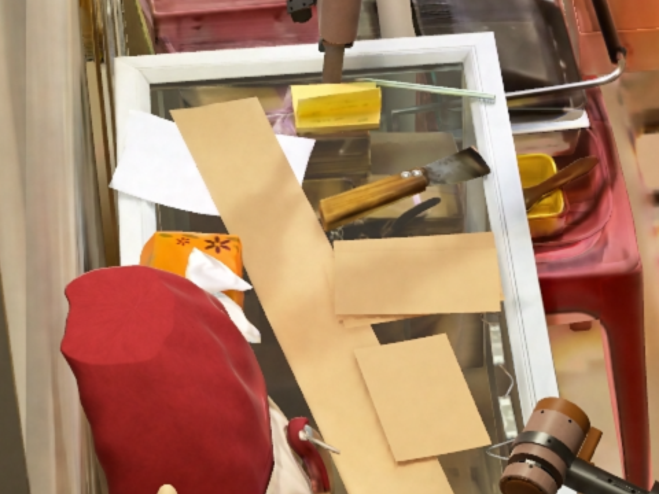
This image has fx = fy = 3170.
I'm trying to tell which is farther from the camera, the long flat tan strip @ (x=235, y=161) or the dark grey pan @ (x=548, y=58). The dark grey pan is farther.
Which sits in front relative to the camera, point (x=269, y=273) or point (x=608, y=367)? Point (x=269, y=273), it seems.
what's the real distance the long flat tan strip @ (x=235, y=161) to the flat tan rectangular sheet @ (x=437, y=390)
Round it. Approximately 0.5 m.
